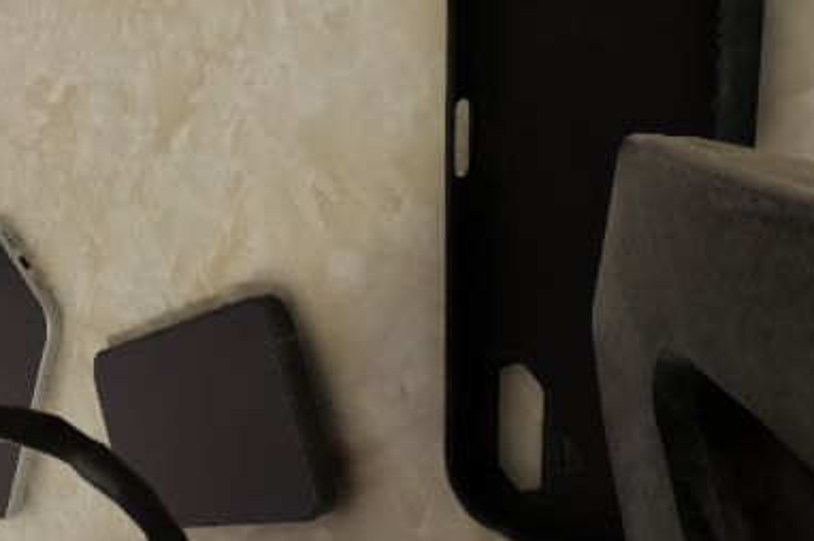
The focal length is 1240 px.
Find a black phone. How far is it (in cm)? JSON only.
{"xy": [180, 414], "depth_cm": 44.1}
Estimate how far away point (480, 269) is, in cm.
31.0
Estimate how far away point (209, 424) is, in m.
0.423
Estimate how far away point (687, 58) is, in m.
0.252
